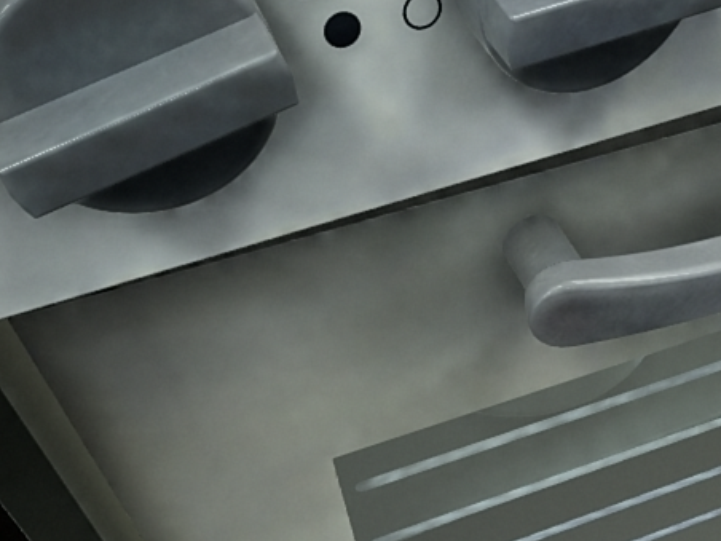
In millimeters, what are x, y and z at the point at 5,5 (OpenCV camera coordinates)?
(-42, -31, 129)

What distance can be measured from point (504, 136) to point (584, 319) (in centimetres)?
4.1

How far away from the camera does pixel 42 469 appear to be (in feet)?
0.658

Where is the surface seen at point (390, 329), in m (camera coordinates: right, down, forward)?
(0.007, 0.013, 0.219)

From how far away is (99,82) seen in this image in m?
0.137

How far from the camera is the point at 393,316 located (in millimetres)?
216

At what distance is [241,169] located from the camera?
153mm

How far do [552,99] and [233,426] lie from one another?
10.3cm

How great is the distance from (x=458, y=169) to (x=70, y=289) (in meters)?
0.071

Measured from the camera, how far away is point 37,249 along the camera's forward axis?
0.550ft

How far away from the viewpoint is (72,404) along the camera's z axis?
0.678 feet

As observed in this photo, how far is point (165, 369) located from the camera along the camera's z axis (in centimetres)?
20.7

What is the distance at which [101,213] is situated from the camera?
0.167 m

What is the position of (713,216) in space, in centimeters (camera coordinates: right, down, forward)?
(8.4, -1.3, 22.5)

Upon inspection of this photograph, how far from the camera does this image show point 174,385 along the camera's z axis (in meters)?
0.211
